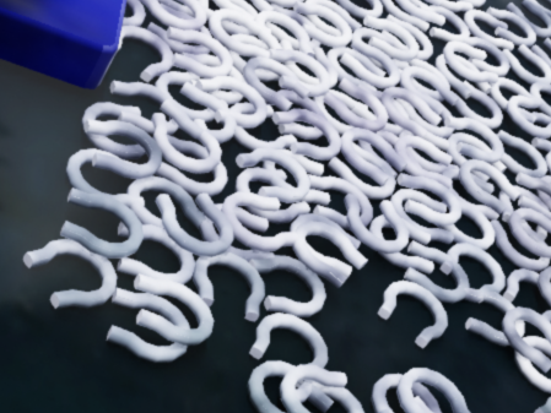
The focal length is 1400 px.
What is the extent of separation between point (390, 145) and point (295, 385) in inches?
4.25

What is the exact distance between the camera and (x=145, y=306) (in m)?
0.324

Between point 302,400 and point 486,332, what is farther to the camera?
point 486,332

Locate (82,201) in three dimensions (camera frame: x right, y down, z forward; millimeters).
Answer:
(-45, -1, 334)

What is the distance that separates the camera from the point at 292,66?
0.426 meters

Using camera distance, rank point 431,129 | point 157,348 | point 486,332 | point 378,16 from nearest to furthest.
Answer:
point 157,348 → point 486,332 → point 431,129 → point 378,16

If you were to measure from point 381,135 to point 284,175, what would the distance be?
5.0cm

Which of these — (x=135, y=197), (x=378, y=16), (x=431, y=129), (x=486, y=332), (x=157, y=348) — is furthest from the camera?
(x=378, y=16)

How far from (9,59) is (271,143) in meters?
0.076

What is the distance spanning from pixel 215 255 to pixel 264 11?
11.6 centimetres

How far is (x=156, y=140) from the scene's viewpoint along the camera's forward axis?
1.197 feet

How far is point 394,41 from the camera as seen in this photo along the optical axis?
1.535 feet

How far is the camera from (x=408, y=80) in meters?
0.447

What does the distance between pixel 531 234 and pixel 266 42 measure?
0.099 meters

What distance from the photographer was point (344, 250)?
36.9 centimetres

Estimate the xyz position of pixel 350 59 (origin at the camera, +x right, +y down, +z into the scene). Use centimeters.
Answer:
(2.3, -4.6, 43.9)

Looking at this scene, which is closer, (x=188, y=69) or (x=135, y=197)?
(x=135, y=197)

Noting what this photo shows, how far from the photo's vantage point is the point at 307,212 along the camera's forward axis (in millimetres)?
379

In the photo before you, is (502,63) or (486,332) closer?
(486,332)

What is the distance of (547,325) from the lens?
0.386 meters

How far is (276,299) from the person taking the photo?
345mm

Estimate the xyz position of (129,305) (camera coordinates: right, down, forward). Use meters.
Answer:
(-0.033, 0.023, 0.322)

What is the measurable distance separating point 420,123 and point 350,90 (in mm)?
27
